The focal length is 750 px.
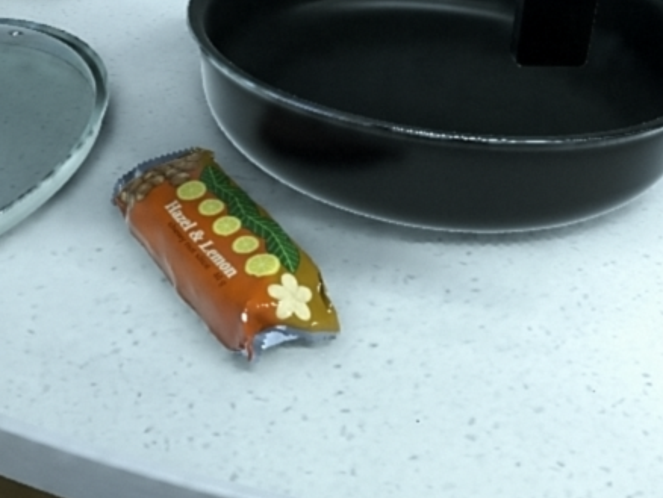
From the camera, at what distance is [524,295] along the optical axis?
286mm

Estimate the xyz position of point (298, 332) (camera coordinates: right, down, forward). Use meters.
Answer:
(-0.011, 0.029, 0.257)

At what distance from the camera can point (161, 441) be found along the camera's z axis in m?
0.229

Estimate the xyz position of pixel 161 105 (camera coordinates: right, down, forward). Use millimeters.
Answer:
(-94, -77, 395)

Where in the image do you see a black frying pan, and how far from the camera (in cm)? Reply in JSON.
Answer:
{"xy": [368, 34], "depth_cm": 46.8}

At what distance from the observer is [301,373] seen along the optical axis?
0.254 metres

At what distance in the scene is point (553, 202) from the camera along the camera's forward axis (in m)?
0.288

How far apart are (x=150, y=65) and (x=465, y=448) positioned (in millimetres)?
306

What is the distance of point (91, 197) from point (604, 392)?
232 millimetres

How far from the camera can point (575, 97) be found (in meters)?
0.410

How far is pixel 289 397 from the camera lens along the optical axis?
0.246 metres

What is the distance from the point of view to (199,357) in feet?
0.845

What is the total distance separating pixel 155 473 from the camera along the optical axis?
8.66 inches
